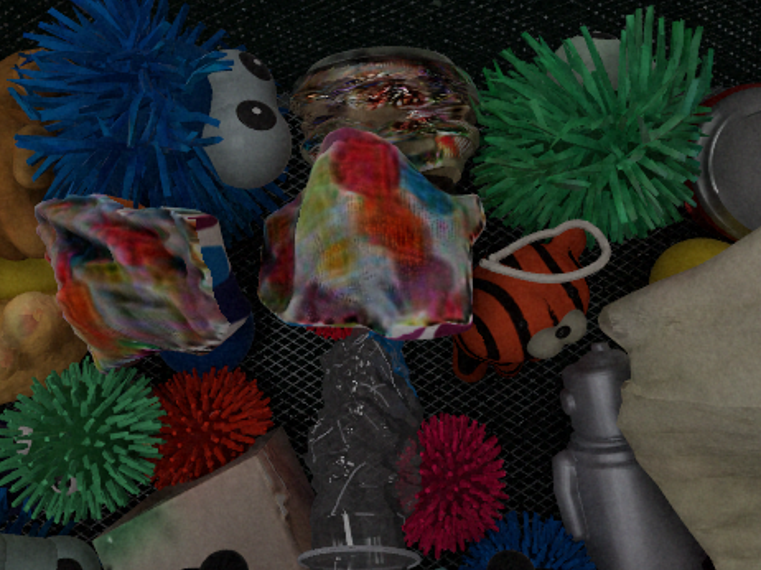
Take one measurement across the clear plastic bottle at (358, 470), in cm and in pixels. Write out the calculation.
True size ≈ 3.1 cm
Endpoints: (309, 469), (418, 472)
Size in the image = √((418 − 309)² + (472 − 469)²) = 109 px
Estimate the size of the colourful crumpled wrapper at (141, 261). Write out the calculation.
True size ≈ 4.4 cm
Endpoints: (124, 199), (167, 350)
Size in the image = √((167 − 124)² + (350 − 199)²) = 157 px
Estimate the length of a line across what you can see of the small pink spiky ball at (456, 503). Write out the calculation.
True size ≈ 3.7 cm
Endpoints: (449, 548), (468, 428)
Size in the image = √((468 − 449)² + (548 − 428)²) = 121 px
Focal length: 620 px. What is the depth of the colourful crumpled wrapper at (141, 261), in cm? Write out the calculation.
Depth = focal length × true size ÷ size in the image = 620 × 4.4 ÷ 157 = 17.4 cm
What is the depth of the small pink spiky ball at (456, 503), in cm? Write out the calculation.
Depth = focal length × true size ÷ size in the image = 620 × 3.7 ÷ 121 = 19.0 cm
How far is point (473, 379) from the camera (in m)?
0.214
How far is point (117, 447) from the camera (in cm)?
16.4
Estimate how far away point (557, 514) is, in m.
0.216
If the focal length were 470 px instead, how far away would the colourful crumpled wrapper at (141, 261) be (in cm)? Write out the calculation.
Depth = focal length × true size ÷ size in the image = 470 × 4.4 ÷ 157 = 13.2 cm
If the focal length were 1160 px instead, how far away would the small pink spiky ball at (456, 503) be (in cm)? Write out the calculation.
Depth = focal length × true size ÷ size in the image = 1160 × 3.7 ÷ 121 = 35.5 cm
